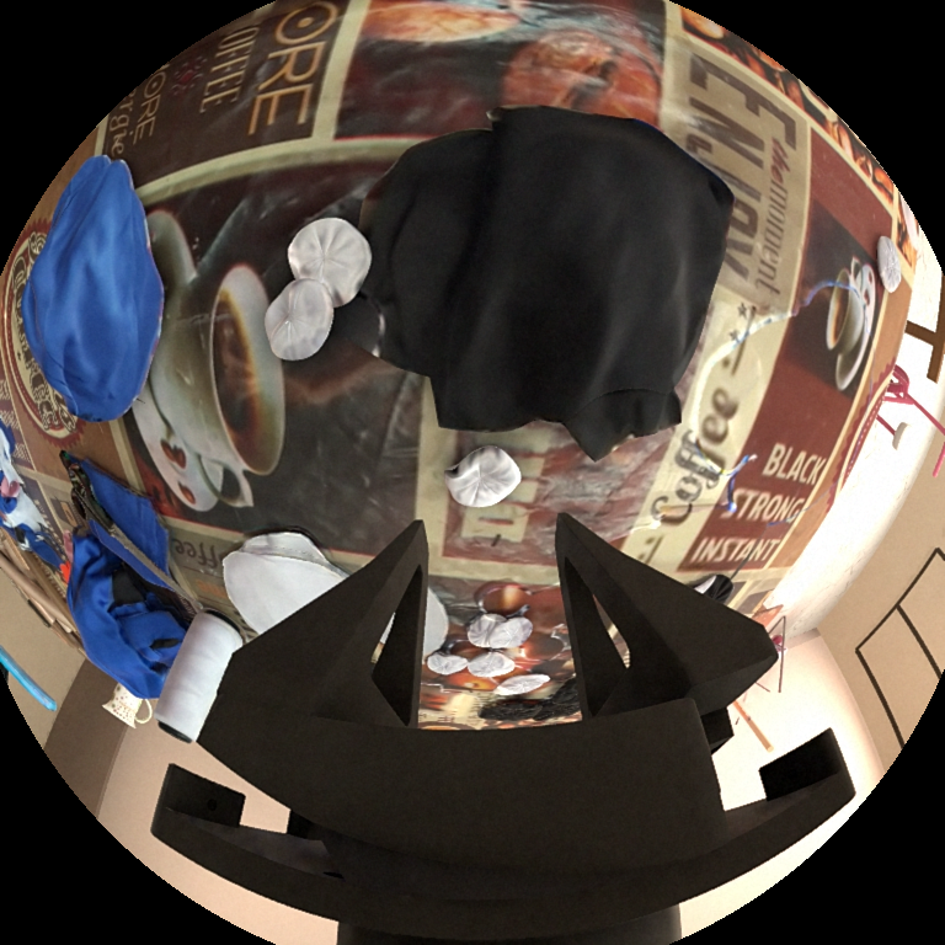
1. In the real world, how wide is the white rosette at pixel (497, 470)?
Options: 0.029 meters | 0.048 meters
0.029 meters
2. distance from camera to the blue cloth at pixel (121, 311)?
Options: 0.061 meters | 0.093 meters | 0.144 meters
0.093 meters
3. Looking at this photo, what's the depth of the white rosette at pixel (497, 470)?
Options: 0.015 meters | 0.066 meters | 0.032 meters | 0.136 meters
0.136 meters
